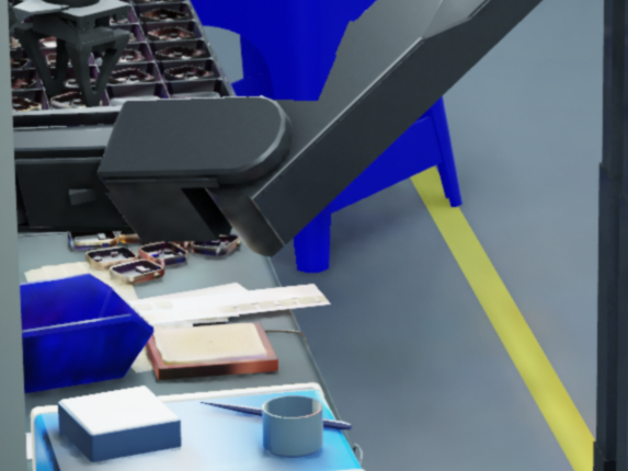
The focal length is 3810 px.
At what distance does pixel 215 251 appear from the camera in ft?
11.91

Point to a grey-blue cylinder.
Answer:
(295, 431)

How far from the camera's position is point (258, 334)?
11.144 feet

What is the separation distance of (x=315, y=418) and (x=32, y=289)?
584mm

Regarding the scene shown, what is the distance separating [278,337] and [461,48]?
404mm

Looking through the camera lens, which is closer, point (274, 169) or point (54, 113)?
point (274, 169)

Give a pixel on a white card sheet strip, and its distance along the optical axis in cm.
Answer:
(219, 307), 349.0 cm

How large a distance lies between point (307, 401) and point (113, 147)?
368mm

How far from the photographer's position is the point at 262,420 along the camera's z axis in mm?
2883

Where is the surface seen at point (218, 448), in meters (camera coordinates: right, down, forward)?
(-0.072, 0.162, 2.899)

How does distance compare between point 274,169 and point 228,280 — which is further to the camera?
point 228,280

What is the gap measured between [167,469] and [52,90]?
94.6 centimetres

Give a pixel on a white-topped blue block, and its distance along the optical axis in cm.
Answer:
(123, 415), 289.8 cm

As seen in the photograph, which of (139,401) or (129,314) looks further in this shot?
(129,314)

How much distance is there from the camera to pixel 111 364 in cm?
332.9

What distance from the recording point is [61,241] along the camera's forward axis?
368.6 cm

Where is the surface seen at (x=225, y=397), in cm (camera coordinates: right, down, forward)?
(-7.0, 12.7, 299.5)

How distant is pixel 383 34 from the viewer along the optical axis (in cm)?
314.3

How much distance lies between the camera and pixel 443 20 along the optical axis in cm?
313.4

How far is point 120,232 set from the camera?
367.8 cm
